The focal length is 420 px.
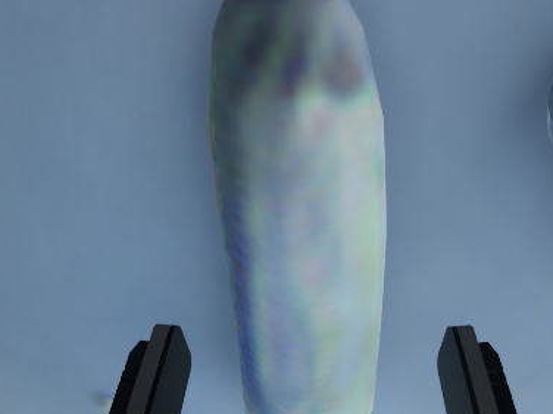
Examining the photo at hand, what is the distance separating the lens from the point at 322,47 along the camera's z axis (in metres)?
0.071

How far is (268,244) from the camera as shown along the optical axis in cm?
9.0

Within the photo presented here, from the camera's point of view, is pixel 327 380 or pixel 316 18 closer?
pixel 316 18

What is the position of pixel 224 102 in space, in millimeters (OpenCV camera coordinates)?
(-10, -20, 80)

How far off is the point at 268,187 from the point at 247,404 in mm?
97

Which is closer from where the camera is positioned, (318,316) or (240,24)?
(240,24)

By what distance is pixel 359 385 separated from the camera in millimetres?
123

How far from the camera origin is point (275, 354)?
0.362ft

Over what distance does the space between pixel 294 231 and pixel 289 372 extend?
0.049 m

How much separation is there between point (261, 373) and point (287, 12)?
9.9 cm

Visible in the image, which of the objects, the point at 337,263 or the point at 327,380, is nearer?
the point at 337,263

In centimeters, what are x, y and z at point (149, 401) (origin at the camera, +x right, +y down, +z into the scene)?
(-3.4, 5.0, 9.8)

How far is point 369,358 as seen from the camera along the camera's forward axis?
0.120 metres

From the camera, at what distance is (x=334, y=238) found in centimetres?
8.9

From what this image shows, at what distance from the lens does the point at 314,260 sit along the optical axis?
91mm

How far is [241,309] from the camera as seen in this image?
0.111 metres
